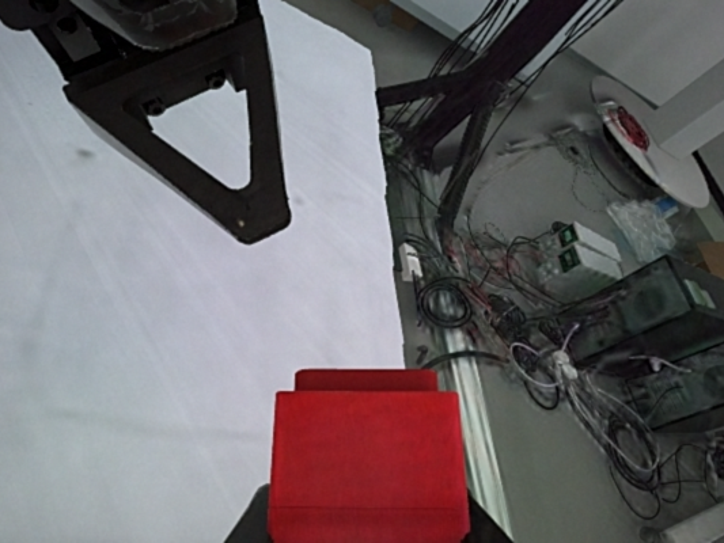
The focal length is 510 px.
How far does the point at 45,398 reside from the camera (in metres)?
0.244

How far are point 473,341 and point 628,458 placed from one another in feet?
1.989

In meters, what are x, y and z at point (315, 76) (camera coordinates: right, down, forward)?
(-0.046, -0.194, 0.506)

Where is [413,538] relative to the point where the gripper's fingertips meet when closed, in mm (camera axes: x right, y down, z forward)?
(8, -5, -22)

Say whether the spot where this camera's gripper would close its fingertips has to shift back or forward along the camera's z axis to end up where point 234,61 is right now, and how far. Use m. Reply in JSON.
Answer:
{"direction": "forward", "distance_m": 0.054}

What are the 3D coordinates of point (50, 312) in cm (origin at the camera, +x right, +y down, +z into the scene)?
(-16.4, 2.2, 26.4)

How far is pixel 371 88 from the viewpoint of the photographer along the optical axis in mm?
552

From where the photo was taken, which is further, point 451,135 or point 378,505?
point 451,135

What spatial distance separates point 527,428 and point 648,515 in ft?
1.449

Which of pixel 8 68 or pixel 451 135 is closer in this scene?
pixel 8 68

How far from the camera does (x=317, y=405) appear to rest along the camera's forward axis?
3.38 inches

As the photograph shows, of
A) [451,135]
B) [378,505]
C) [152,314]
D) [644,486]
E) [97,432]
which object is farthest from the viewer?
[451,135]

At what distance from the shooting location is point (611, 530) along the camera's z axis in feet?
4.191

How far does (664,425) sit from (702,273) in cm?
45.8

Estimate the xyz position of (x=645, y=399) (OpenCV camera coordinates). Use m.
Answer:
(0.862, 0.390, 1.575)

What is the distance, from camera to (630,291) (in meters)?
1.421

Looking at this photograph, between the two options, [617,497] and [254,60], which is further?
[617,497]

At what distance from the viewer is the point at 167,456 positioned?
261 mm

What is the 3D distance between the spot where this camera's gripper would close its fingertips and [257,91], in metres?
0.110

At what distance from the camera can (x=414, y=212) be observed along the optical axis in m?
1.490

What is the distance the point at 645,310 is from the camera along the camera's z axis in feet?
4.530

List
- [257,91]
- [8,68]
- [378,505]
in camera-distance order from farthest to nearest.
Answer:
[8,68] > [257,91] > [378,505]

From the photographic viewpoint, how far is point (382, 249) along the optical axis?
43.2 cm

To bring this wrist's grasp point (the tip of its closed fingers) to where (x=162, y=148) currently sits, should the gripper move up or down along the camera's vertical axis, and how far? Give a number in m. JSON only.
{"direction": "up", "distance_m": 0.079}

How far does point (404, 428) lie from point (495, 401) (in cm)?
127.3

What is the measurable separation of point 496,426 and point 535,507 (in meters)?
0.190
